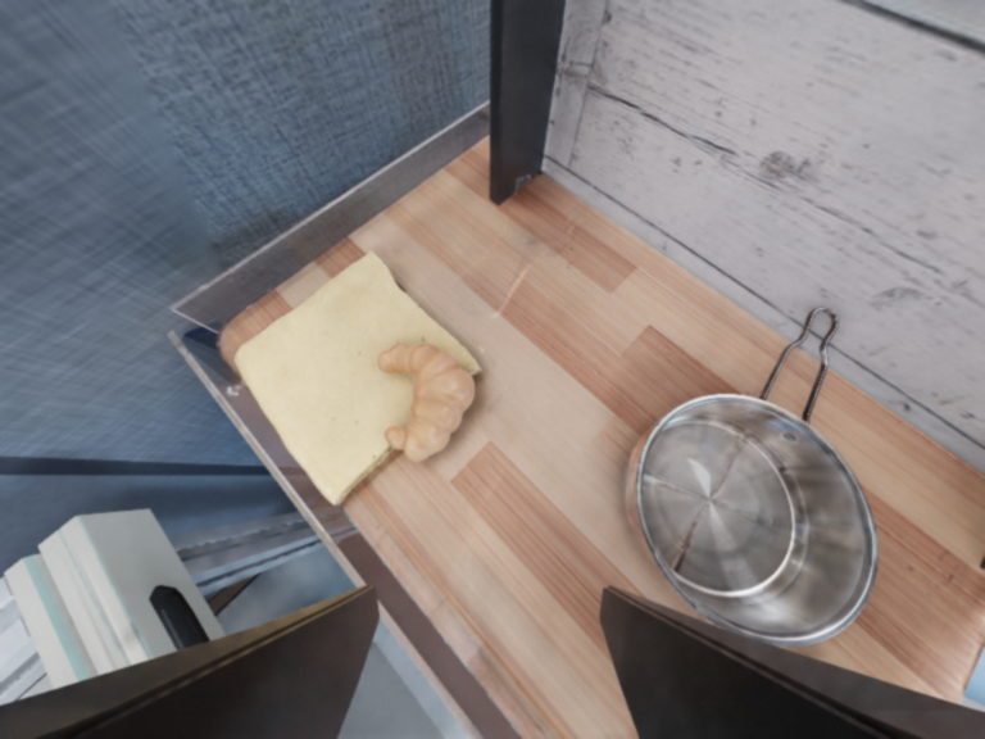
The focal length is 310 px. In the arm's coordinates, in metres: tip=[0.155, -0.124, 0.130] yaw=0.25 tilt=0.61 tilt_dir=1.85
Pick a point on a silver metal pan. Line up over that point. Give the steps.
Silver metal pan: pixel (789, 503)
Where the gripper would land: (493, 542)
Gap right in the picture ≈ 0.150 m
Gap up in the picture ≈ 0.018 m
Picture right, in the arm's axes = (cos(yaw), sin(yaw)) = (cos(0.25), sin(0.25)) = (0.969, 0.247)
Picture up, in the arm's axes = (-sin(yaw), cos(yaw)) = (-0.247, 0.969)
Move = gap right × picture right + gap up × picture up = 0.150 × (0.969, 0.247) + 0.018 × (-0.247, 0.969) = (0.141, 0.054) m
Goal = tip + move = (0.155, -0.124) + (0.141, 0.054) = (0.296, -0.070) m
Distance to move = √(0.141² + 0.054²) = 0.151 m
Lined up already (within 0.02 m)? 0.151 ≥ 0.02, so no
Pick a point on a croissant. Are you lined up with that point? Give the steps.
Croissant: pixel (437, 370)
Where the gripper would land: (493, 542)
Gap right in the picture ≈ -0.027 m
Gap up in the picture ≈ 0.082 m
Picture right, in the arm's axes = (cos(yaw), sin(yaw)) = (cos(0.25), sin(0.25)) = (0.969, 0.247)
Picture up, in the arm's axes = (-sin(yaw), cos(yaw)) = (-0.247, 0.969)
Move = gap right × picture right + gap up × picture up = -0.027 × (0.969, 0.247) + 0.082 × (-0.247, 0.969) = (-0.046, 0.073) m
Goal = tip + move = (0.155, -0.124) + (-0.046, 0.073) = (0.109, -0.051) m
Distance to move = √((-0.046)² + 0.073²) = 0.086 m
Lined up (within 0.02 m)? 0.086 ≥ 0.02, so no
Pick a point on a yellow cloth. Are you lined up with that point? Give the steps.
Yellow cloth: pixel (346, 415)
Where the gripper would land: (493, 542)
Gap right in the picture ≈ -0.079 m
Gap up in the picture ≈ 0.062 m
Picture right, in the arm's axes = (cos(yaw), sin(yaw)) = (cos(0.25), sin(0.25)) = (0.969, 0.247)
Picture up, in the arm's axes = (-sin(yaw), cos(yaw)) = (-0.247, 0.969)
Move = gap right × picture right + gap up × picture up = -0.079 × (0.969, 0.247) + 0.062 × (-0.247, 0.969) = (-0.092, 0.041) m
Goal = tip + move = (0.155, -0.124) + (-0.092, 0.041) = (0.063, -0.083) m
Distance to move = √((-0.092)² + 0.041²) = 0.101 m
Lined up (within 0.02 m)? 0.101 ≥ 0.02, so no
